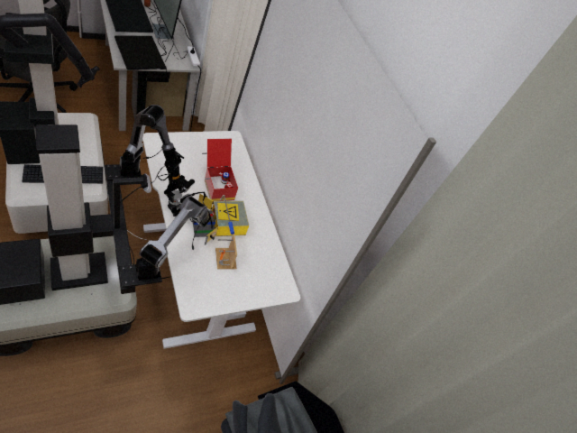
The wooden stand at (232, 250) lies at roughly two hundred twenty-seven centimetres from the camera.
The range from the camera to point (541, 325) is one hundred twenty-two centimetres.
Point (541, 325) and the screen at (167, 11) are three hundred fifteen centimetres apart.
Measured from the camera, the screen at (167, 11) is three hundred thirty-three centimetres away.
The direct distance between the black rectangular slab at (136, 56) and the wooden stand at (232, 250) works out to one hundred eighty centimetres.
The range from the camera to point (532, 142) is one hundred twenty-one centimetres.
